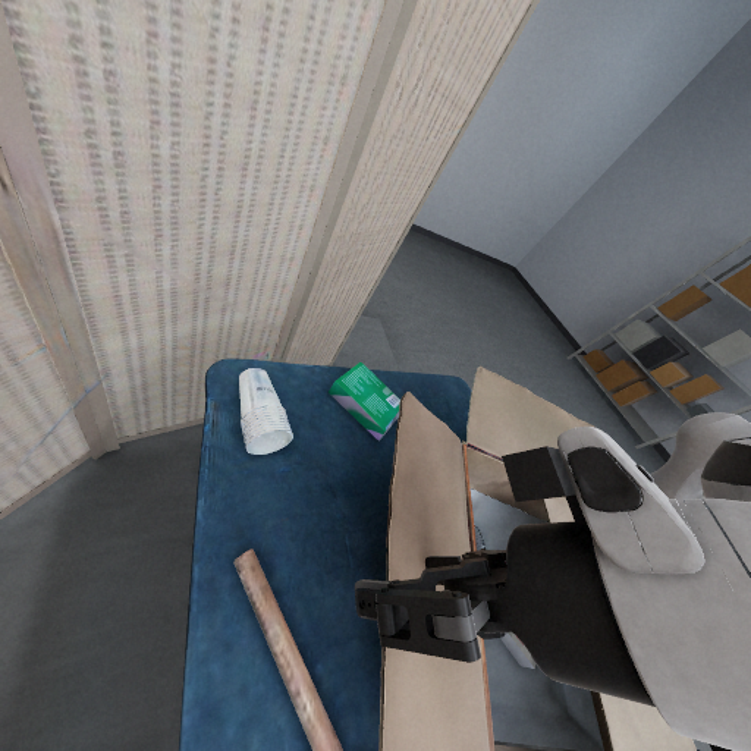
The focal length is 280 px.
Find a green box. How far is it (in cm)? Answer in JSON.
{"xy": [364, 392], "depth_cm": 59.5}
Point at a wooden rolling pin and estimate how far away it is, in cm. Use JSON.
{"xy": [288, 654], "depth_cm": 32.9}
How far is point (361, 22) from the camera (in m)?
0.405
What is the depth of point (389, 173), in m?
0.702
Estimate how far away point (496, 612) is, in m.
0.154
